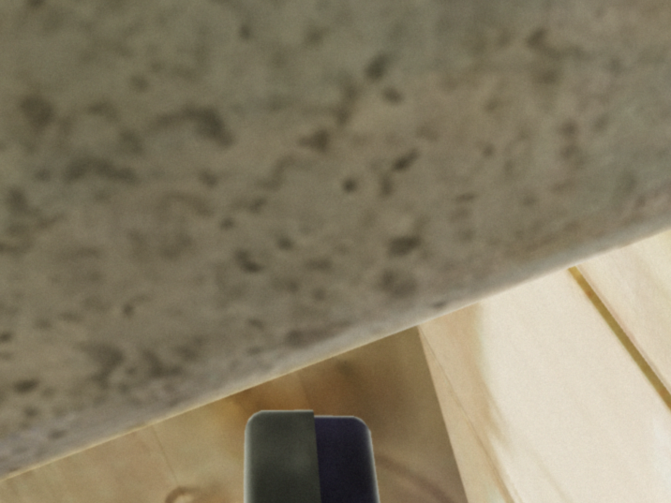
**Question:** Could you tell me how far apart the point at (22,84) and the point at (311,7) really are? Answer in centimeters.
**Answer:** 4.8cm.

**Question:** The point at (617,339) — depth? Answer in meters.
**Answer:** 0.548m.

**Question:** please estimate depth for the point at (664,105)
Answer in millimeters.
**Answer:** 260mm.

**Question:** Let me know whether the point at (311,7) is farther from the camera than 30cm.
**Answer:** No.

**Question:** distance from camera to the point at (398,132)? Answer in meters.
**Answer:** 0.248m.

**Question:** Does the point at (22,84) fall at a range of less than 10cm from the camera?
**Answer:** No.

